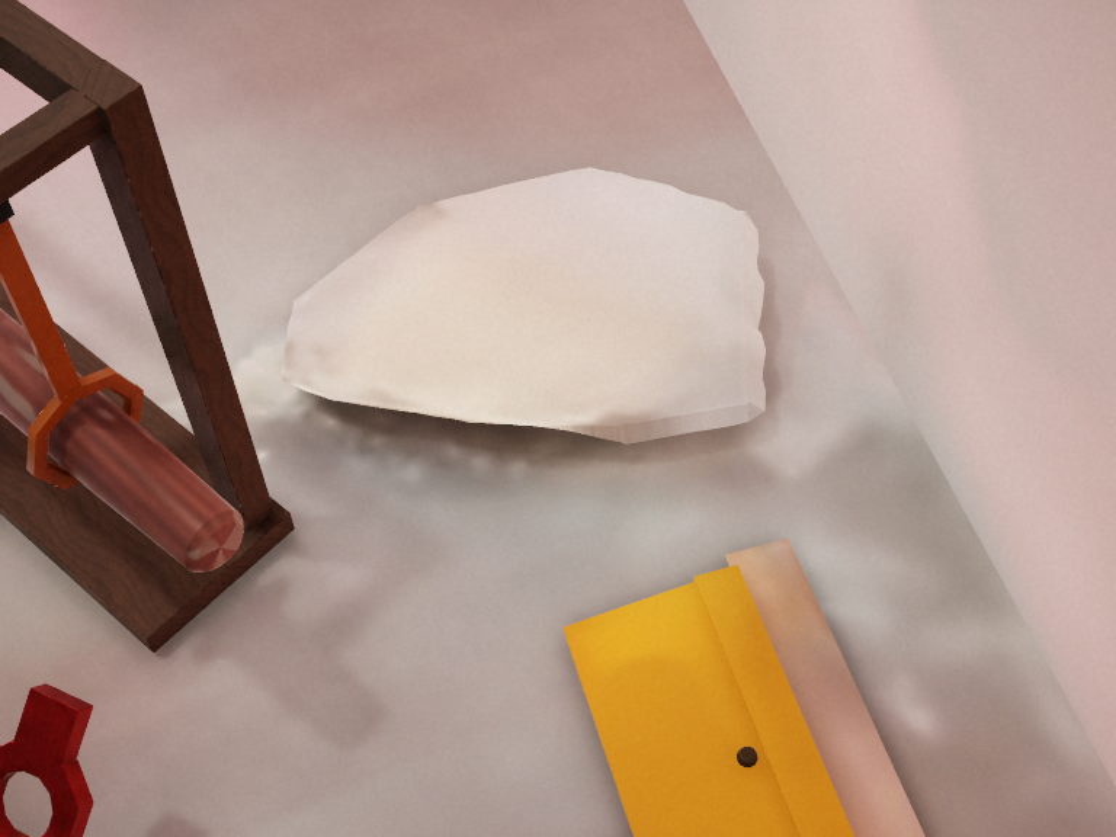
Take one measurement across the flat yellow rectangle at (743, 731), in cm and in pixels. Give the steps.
Physical size ≈ 11.7 cm
Endpoints: (617, 788), (854, 682)
Size in the image = √((854 − 617)² + (788 − 682)²) = 260 px
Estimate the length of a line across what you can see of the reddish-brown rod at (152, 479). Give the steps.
Physical size ≈ 3.0 cm
Endpoints: (122, 516), (173, 454)
Size in the image = √((173 − 122)² + (516 − 454)²) = 80 px
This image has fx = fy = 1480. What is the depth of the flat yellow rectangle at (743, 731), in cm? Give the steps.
Depth = focal length × physical size / size in the image = 1480 × 11.7 / 260 = 66.6 cm
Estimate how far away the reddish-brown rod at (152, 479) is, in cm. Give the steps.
Depth = focal length × physical size / size in the image = 1480 × 3.0 / 80 = 55.5 cm
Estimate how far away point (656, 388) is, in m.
0.719
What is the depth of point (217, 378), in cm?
61.0
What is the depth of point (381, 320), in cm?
75.0
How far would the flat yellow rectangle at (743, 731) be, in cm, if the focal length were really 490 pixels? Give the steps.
Depth = focal length × physical size / size in the image = 490 × 11.7 / 260 = 22.1 cm
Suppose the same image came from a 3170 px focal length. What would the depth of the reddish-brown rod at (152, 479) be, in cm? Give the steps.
Depth = focal length × physical size / size in the image = 3170 × 3.0 / 80 = 118.9 cm
